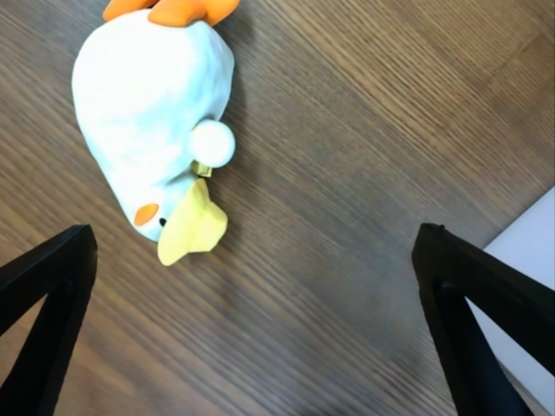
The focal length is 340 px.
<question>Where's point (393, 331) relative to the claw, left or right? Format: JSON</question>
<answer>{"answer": "right"}</answer>
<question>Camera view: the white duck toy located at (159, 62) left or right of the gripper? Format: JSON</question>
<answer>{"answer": "left"}</answer>
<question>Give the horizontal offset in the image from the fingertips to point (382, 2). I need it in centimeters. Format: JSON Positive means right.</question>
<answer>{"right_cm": 7.6}</answer>
